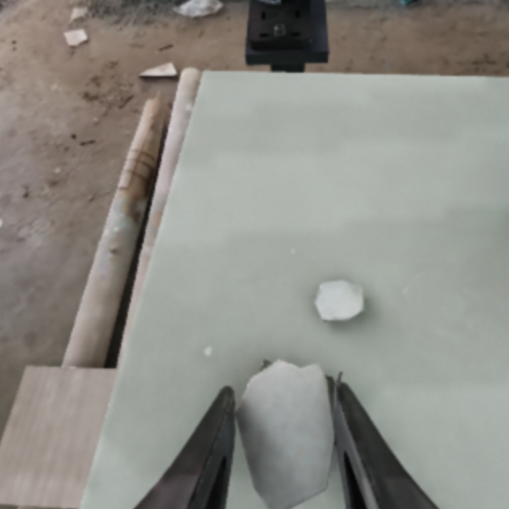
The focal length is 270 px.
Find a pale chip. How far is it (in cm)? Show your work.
Location: (346, 301)
Opposite edges: (313, 303), (363, 298)
Apparent size = √((363 - 313)² + (303 - 298)²) = 50 px
Real size ≈ 2.5 cm
Depth = focal length · real size / apparent size = 270 · 2.5 / 50 = 13.5 cm
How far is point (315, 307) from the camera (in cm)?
14.1
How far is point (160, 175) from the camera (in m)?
0.569
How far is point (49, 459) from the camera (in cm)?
37.5
